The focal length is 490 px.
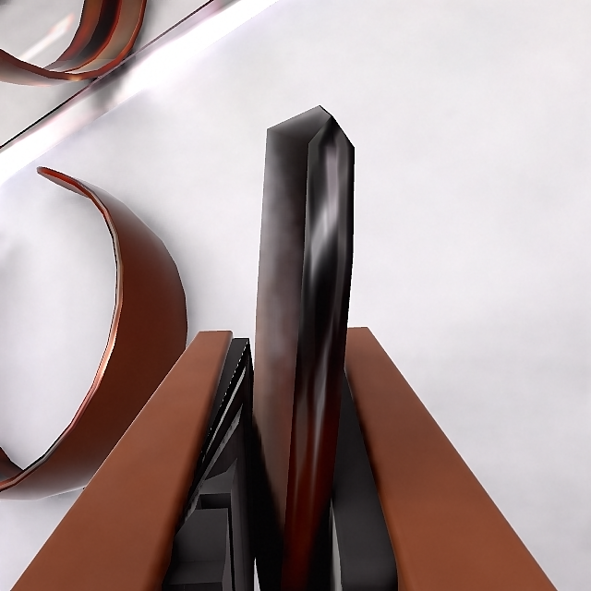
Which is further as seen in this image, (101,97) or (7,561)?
(101,97)

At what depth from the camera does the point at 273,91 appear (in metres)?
0.225

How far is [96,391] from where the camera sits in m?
0.168

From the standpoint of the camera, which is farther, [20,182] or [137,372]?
[20,182]

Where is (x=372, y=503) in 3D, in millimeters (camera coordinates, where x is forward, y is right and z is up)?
(31, 5, -13)

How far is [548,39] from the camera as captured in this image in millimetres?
183

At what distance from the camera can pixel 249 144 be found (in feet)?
0.732

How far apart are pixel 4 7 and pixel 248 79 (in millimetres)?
210

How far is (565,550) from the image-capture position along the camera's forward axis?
0.146 metres

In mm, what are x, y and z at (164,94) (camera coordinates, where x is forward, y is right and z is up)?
(250, -66, 102)

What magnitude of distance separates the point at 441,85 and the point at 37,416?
231 millimetres

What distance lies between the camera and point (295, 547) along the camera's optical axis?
33mm

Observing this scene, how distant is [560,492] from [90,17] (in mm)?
316

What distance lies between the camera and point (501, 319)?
16.7cm

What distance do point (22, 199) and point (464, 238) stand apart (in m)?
0.233

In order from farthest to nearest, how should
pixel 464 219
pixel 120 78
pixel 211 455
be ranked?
pixel 120 78 > pixel 464 219 > pixel 211 455

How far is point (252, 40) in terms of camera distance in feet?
0.777
